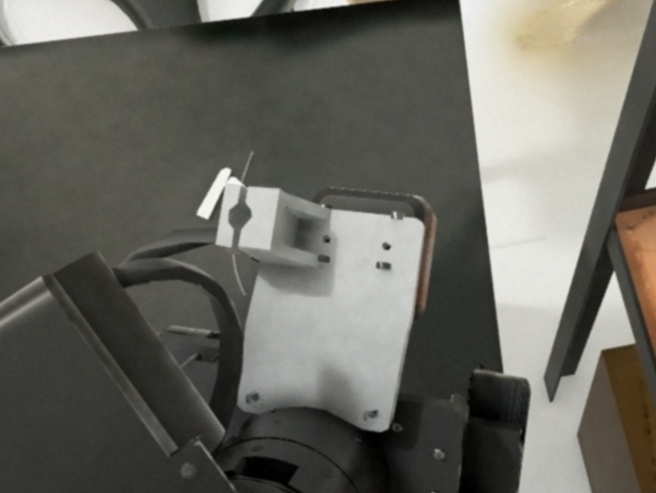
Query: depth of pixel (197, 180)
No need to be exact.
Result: 57 cm.
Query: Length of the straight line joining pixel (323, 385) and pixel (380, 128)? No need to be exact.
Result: 27 cm.
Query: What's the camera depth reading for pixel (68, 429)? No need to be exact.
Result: 21 cm.
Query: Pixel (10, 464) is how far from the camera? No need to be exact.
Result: 21 cm.
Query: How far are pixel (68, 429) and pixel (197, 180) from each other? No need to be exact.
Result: 36 cm.
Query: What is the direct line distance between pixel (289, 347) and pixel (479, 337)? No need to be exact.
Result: 21 cm.
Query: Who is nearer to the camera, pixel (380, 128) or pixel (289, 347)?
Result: Pixel (289, 347).
